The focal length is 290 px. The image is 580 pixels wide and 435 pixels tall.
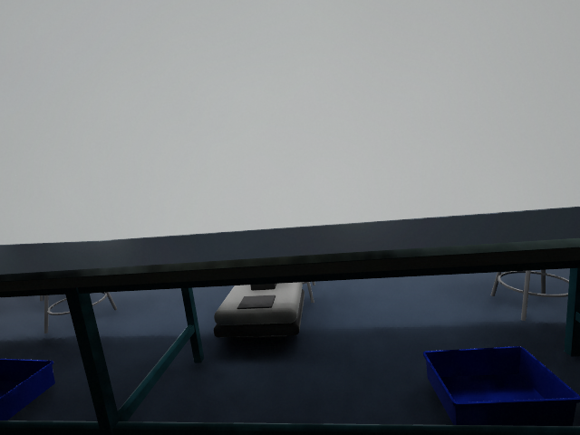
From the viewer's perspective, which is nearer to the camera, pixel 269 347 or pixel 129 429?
pixel 129 429

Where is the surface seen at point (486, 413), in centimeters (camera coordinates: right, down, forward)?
(66.9, 66.9, 100.2)

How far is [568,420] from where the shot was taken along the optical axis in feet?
3.25

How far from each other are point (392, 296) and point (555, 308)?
0.88 meters

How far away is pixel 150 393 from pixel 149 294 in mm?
1305

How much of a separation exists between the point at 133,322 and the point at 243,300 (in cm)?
90.3

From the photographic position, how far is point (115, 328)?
198.7cm

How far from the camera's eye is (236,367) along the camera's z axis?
4.821 feet

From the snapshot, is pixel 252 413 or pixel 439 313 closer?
pixel 252 413

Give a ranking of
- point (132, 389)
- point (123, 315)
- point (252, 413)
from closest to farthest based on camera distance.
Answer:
point (252, 413) < point (132, 389) < point (123, 315)

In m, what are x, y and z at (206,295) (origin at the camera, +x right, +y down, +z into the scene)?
(-0.674, 0.631, 2.363)

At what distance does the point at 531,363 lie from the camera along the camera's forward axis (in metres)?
1.17

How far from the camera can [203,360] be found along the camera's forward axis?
155.4 centimetres

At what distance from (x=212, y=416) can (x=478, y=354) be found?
44.79 inches

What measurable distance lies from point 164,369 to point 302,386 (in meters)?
0.59

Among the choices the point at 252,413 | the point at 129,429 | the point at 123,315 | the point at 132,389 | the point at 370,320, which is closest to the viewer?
the point at 129,429

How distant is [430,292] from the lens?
2.04 m

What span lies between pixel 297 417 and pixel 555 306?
5.384 feet

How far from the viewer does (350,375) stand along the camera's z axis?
133.5cm

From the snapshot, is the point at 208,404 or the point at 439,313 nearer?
the point at 208,404

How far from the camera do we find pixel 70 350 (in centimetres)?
177.9

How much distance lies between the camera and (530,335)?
148.0 centimetres

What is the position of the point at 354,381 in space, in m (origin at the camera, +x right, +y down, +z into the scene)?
(0.286, 0.725, 1.295)
